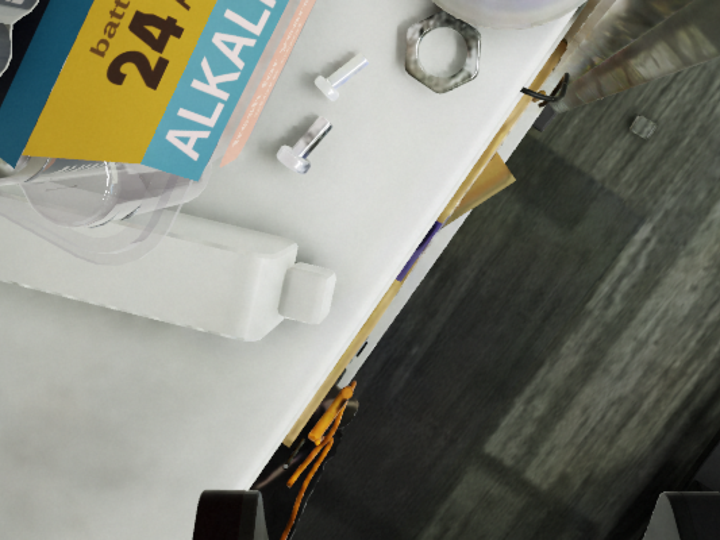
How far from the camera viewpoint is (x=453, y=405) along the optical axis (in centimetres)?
160.8

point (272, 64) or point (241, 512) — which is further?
point (272, 64)

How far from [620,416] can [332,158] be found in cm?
147.0

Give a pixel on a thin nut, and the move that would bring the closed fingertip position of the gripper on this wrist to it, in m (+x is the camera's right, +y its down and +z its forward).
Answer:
(457, 78), offset (0.006, -0.066, 0.057)

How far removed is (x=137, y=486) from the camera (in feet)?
0.682

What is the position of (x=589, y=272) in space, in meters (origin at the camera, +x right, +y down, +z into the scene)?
(0.377, 0.003, 1.538)

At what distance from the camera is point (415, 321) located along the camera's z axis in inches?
62.85

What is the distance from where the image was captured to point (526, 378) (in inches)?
62.26

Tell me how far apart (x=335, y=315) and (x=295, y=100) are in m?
0.044

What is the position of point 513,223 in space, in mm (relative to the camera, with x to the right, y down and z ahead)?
(253, -77, 1545)

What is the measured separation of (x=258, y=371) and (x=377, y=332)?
3.999 feet

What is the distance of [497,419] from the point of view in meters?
1.600

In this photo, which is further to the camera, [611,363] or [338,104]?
[611,363]

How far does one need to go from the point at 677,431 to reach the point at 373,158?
1.492m

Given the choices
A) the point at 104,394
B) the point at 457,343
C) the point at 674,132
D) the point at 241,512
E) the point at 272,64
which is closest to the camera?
the point at 241,512

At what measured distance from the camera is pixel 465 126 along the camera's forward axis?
0.606 ft

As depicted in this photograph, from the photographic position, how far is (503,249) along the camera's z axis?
5.100ft

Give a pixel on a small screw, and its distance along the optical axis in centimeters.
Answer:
(331, 87), 18.2 centimeters

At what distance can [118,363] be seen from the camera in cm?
20.4
